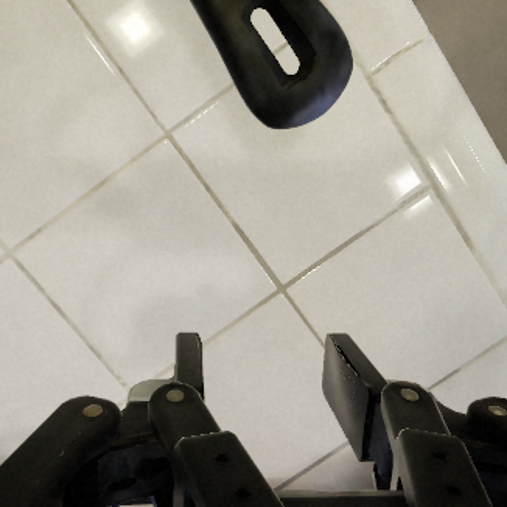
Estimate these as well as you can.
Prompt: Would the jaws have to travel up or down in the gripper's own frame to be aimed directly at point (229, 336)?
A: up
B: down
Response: B

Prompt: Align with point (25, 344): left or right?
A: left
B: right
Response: A

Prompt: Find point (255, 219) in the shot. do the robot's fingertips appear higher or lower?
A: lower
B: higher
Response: A

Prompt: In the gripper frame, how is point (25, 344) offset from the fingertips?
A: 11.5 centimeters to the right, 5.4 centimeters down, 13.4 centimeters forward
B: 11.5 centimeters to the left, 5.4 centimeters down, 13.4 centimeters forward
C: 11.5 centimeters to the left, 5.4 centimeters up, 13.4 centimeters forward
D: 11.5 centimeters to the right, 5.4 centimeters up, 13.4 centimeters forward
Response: B

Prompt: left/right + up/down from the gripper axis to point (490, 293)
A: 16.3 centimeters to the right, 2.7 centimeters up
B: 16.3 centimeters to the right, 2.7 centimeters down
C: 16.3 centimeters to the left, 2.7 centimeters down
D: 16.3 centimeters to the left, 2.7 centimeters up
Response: B

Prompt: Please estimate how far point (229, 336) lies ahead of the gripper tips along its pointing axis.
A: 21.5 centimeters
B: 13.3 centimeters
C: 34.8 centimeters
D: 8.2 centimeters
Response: B

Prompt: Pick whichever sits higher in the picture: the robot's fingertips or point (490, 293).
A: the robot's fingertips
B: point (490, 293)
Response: B

